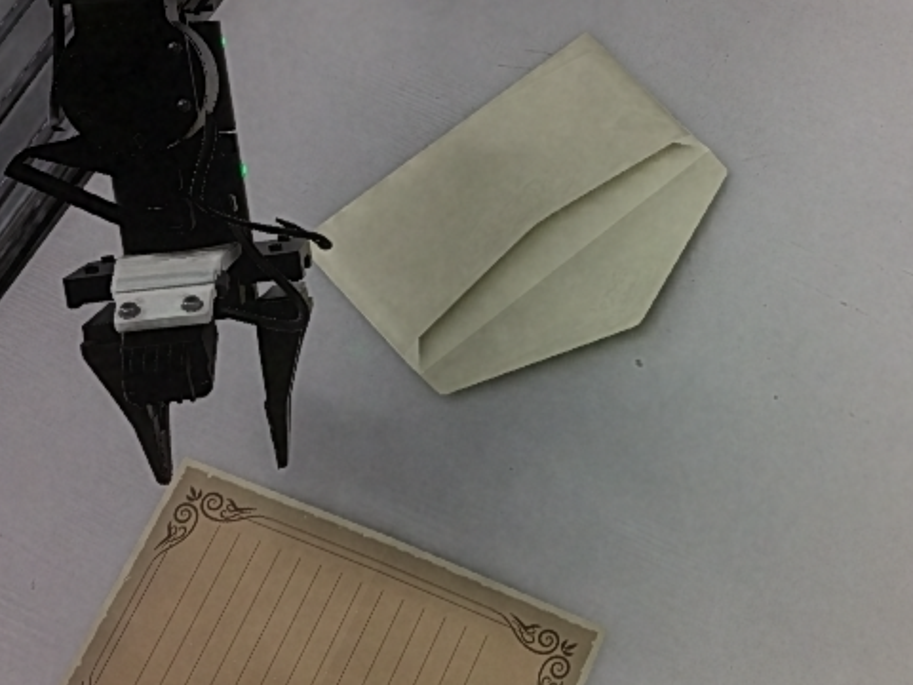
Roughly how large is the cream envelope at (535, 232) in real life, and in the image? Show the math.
Real size ≈ 21.7 cm
Opposite edges: (387, 340), (682, 126)
Size in the image = √((682 − 387)² + (340 − 126)²) = 364 px
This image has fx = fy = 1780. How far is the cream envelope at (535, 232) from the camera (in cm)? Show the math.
Depth = focal length × real size ÷ size in the image = 1780 × 21.7 ÷ 364 = 106.1 cm
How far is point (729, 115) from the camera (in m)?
1.068
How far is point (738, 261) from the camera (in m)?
1.029
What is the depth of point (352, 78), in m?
1.062
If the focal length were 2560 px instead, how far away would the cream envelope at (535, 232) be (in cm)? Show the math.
Depth = focal length × real size ÷ size in the image = 2560 × 21.7 ÷ 364 = 152.6 cm
